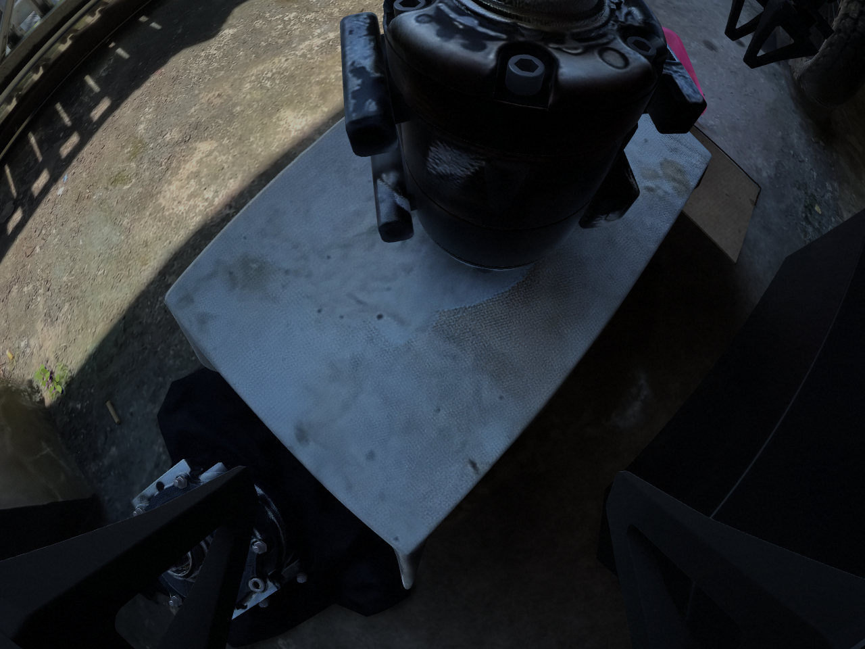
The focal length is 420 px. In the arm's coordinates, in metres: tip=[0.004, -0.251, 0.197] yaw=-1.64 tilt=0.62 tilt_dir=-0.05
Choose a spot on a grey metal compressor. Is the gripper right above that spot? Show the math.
Grey metal compressor: at (522, 147)
Spot straight below the gripper: (440, 452)
Gap right in the image ≈ 0.031 m
Gap up in the image ≈ 0.115 m
Image right, in the arm's axes = (cos(yaw), sin(yaw)) = (cos(-1.64), sin(-1.64)) = (-0.069, -0.998)
Image up, in the arm's axes = (-sin(yaw), cos(yaw)) = (0.998, -0.069)
Move = gap right × image right + gap up × image up = 0.031 × (-0.069, -0.998) + 0.115 × (0.998, -0.069) = (0.113, -0.039) m
Goal = tip + move = (0.004, -0.251) + (0.113, -0.039) = (0.117, -0.290) m
Distance to move = √(0.113² + (-0.039)²) = 0.120 m
Lined up (within 0.02 m)? 0.120 ≥ 0.02, so no
